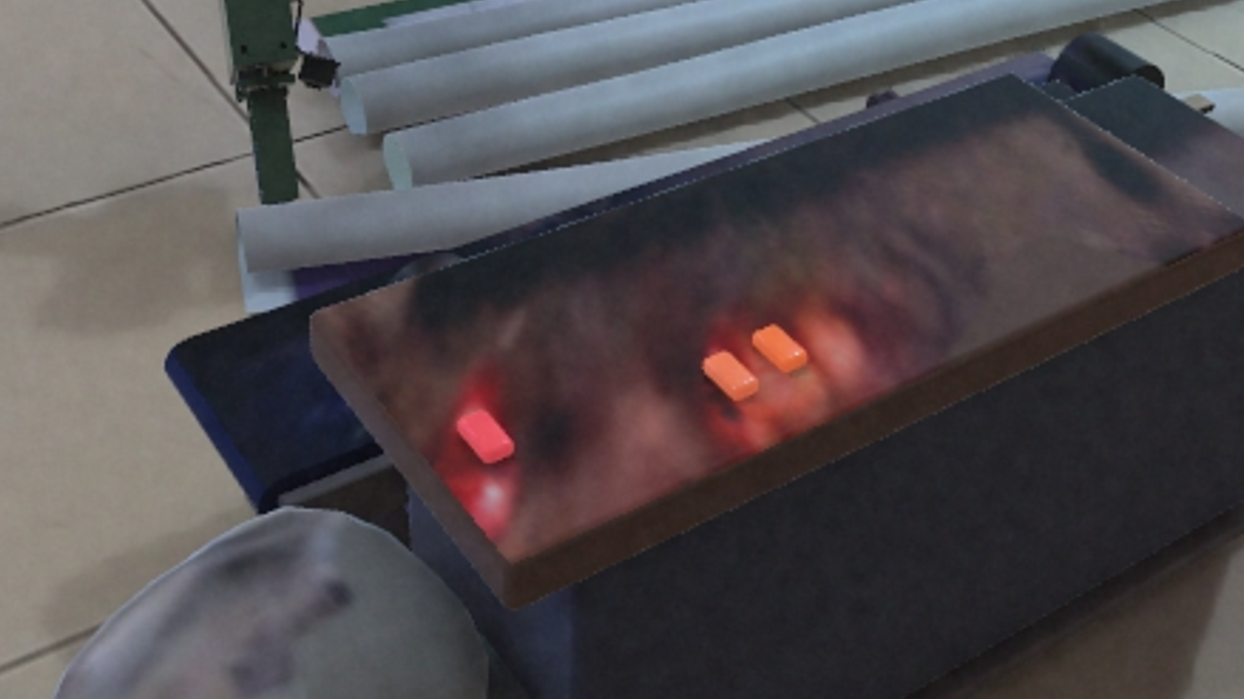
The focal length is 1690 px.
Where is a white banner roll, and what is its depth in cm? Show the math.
Location: (756, 75)
Edge pixels: (872, 11), (887, 70)
Size in the image = √((887 - 872)² + (70 - 11)²) = 61 px
True size ≈ 5.5 cm
Depth = focal length × true size / size in the image = 1690 × 5.5 / 61 = 152.4 cm
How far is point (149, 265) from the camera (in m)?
1.210
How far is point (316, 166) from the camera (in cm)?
132.9
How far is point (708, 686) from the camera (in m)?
0.781
